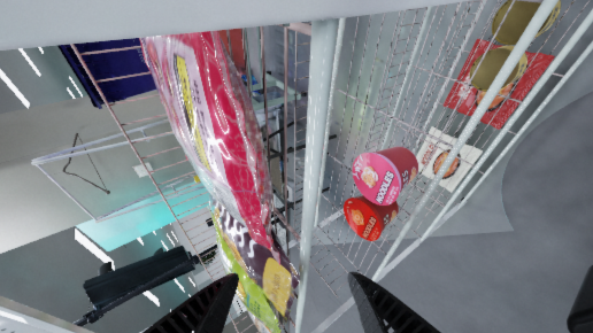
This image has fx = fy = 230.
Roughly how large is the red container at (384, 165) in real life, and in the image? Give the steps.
True size ≈ 10.5 cm
Opposite edges: (362, 192), (406, 148)
Size in the image = √((406 - 362)² + (192 - 148)²) = 62 px
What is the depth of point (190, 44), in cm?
10.6
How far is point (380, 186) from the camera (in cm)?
36.2
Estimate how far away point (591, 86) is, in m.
0.560
